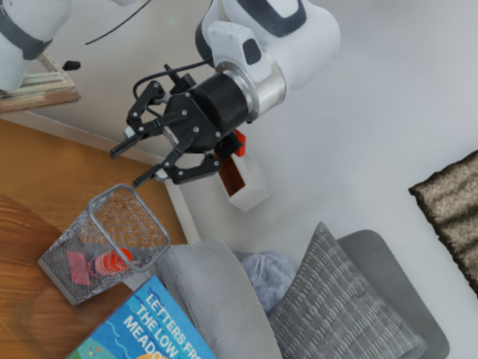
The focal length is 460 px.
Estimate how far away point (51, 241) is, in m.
0.604
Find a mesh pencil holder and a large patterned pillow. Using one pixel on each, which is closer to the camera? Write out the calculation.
Mesh pencil holder: at (78, 294), depth ≈ 58.0 cm
Large patterned pillow: at (336, 305), depth ≈ 169.9 cm
Depths: 58.0 < 169.9
Answer: mesh pencil holder
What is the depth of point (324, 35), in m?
0.617
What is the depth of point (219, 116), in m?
0.564
